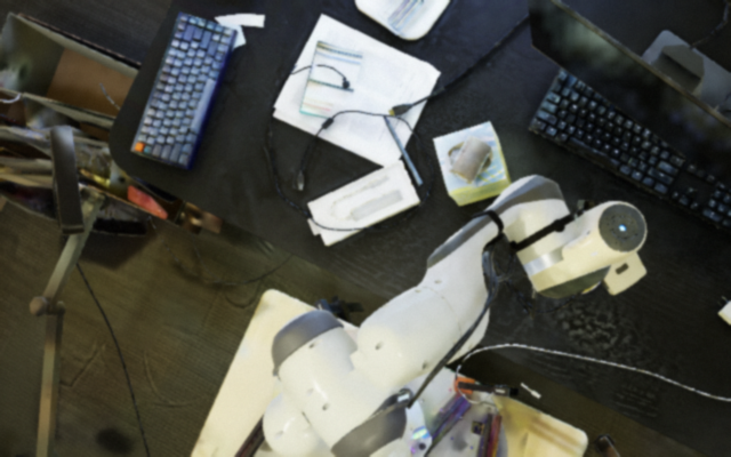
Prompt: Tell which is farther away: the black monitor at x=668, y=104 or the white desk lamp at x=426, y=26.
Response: white desk lamp

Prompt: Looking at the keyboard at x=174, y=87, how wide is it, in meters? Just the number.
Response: 0.13

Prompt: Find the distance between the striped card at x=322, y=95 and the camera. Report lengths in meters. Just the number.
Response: 2.32

